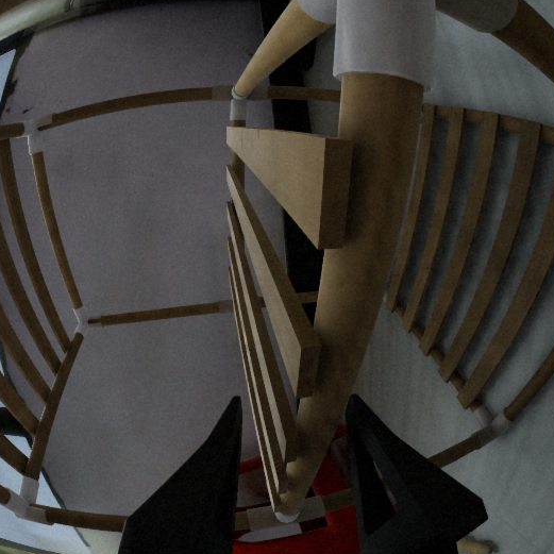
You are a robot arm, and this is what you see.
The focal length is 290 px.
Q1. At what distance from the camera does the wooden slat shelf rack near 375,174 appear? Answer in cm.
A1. 5.3

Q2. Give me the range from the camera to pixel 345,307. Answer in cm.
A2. 6.9

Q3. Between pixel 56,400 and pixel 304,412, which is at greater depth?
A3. pixel 56,400

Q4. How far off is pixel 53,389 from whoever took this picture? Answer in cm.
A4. 28.0

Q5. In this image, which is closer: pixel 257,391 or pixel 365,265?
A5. pixel 365,265

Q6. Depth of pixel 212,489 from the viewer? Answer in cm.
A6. 6.0

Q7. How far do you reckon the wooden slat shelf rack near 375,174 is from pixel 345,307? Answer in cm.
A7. 3.2

